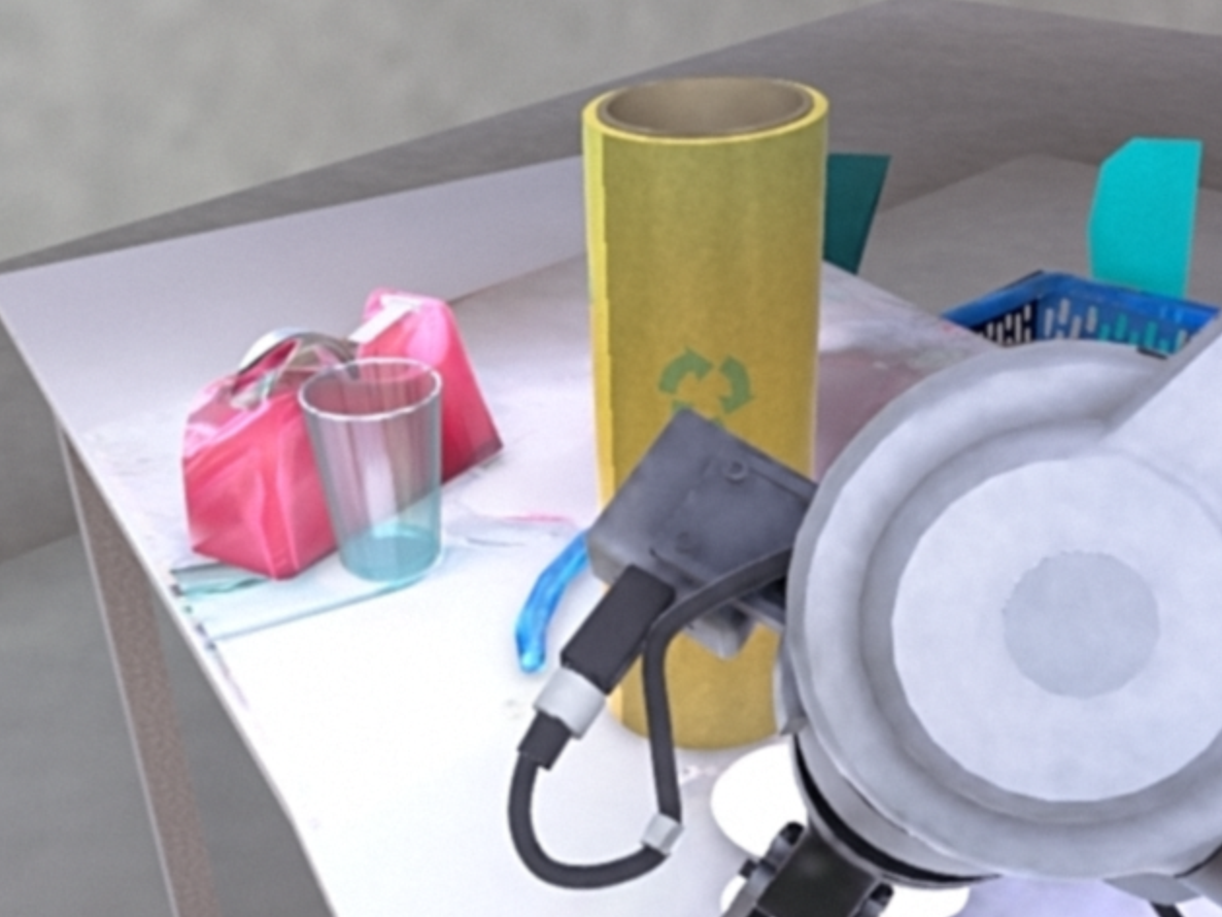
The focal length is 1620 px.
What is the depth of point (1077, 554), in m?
0.240
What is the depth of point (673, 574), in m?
0.357
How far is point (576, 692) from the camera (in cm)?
34.6
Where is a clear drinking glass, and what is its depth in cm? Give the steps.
Position in the image: (358, 430)
Opposite edges: (370, 359), (370, 582)
Size in pixels = 582 − 359 = 223 px
True size ≈ 11.7 cm
Distance = focal length × true size / size in pixels = 1620 × 11.7 / 223 = 85.0 cm
